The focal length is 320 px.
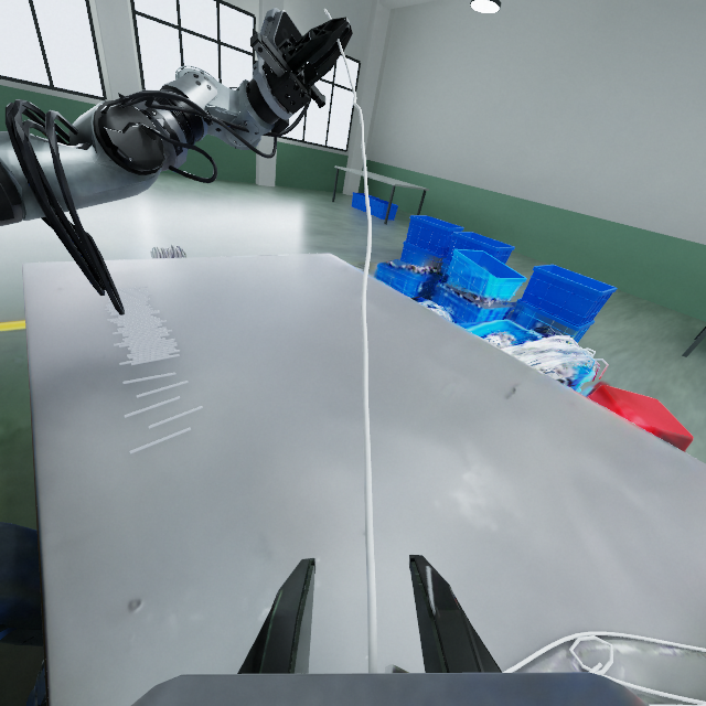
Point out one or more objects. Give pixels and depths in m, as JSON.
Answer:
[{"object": "wired component", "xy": [372, 598], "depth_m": 0.109}]

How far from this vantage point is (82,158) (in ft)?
0.940

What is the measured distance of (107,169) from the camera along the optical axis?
11.97 inches

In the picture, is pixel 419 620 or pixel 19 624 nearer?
pixel 419 620

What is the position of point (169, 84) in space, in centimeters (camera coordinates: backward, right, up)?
(-36.5, -21.1, 30.9)

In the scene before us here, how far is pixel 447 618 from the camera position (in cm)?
8.2

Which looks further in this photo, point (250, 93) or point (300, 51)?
point (250, 93)

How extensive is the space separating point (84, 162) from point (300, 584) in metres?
0.383

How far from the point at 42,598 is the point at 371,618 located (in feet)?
1.266

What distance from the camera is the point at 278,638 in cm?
7.9

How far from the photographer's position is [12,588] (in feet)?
1.194

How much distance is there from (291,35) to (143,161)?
0.269 metres

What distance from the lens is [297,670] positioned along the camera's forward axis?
0.251 feet

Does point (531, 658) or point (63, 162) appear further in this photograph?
point (531, 658)

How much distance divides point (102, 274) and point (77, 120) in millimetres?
161

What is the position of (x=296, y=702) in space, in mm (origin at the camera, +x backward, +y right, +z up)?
(-22, -4, -24)

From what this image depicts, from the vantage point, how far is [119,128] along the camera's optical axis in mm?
300

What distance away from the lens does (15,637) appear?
0.401 metres
